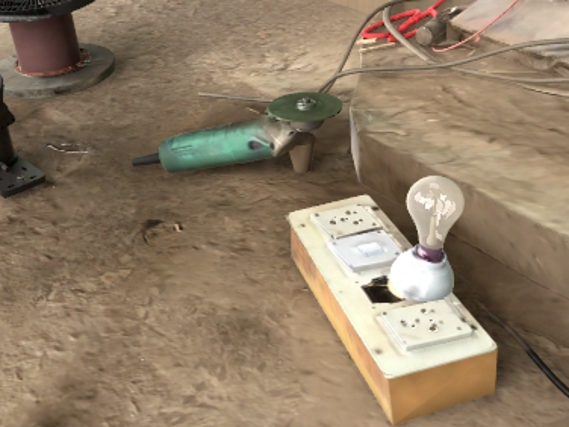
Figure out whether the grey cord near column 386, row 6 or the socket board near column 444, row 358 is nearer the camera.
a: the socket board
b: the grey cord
a
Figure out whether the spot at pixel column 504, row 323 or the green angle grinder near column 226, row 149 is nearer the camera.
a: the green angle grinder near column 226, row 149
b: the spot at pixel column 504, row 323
b
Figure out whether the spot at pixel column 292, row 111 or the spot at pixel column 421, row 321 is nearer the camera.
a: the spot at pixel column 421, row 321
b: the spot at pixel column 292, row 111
a
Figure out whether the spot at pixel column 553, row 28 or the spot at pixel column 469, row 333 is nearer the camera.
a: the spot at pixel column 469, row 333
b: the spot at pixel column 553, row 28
a
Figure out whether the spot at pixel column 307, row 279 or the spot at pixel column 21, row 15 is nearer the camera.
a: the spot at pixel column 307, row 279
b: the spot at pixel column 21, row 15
a
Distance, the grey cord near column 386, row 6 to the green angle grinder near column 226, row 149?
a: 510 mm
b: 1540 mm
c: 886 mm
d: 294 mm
a
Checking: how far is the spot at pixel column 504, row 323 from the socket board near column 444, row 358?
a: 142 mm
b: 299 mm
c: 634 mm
a
